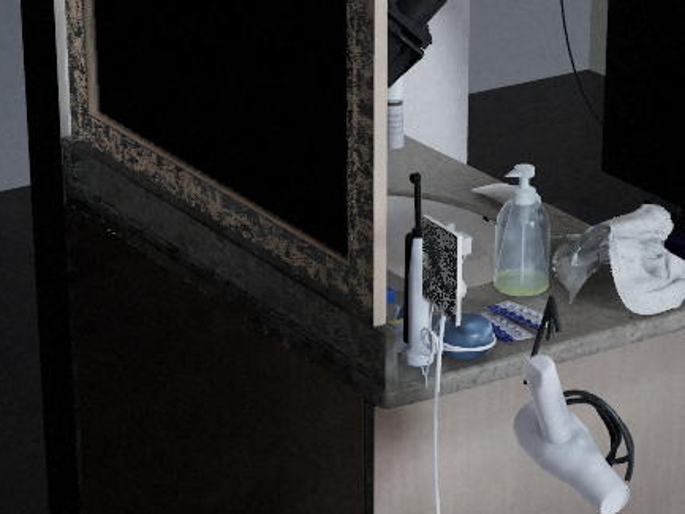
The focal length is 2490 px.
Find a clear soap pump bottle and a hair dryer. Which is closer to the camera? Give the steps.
Clear soap pump bottle: pixel (521, 236), depth ~ 336.9 cm
Hair dryer: pixel (549, 418), depth ~ 287.1 cm
Compare the depths: 287.1 < 336.9
Closer to the camera: hair dryer
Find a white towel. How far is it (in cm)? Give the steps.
Pixel: (668, 283)
Opposite edges: (614, 218), (647, 314)
Span in the image = sqrt((647 - 614)**2 + (314 - 218)**2) = 102 px
True span ~ 13.9 cm
Depth = focal length * true span / span in the image = 2490 * 13.9 / 102 = 339.3 cm
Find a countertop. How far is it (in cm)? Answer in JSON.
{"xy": [378, 358], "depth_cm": 312.0}
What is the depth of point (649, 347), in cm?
338.0
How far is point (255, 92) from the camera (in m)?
3.262
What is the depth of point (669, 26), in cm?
248.7
